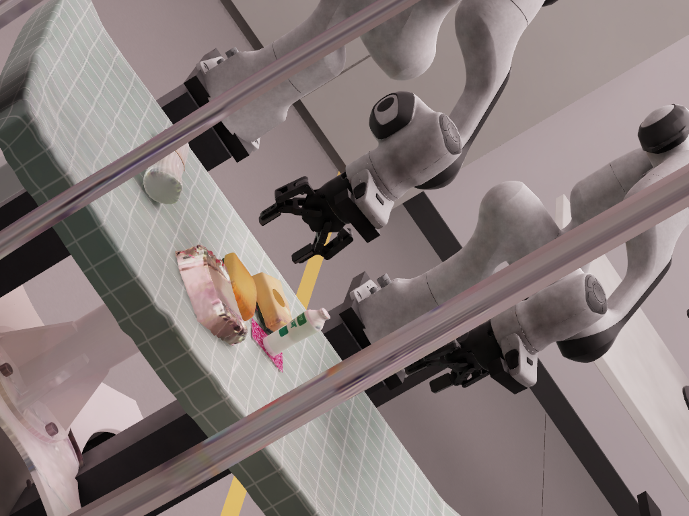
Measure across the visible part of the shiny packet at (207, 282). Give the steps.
True size ≈ 16.4 cm
Edge pixels: (195, 246), (229, 344)
Size in the image = √((229 - 195)² + (344 - 246)²) = 104 px
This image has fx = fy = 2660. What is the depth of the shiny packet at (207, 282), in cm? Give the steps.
Depth = focal length × true size / size in the image = 2660 × 16.4 / 104 = 419.5 cm
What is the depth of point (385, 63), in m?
4.605
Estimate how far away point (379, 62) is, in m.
4.615
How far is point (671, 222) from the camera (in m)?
4.412
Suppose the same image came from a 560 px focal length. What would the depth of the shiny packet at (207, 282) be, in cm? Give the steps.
Depth = focal length × true size / size in the image = 560 × 16.4 / 104 = 88.3 cm
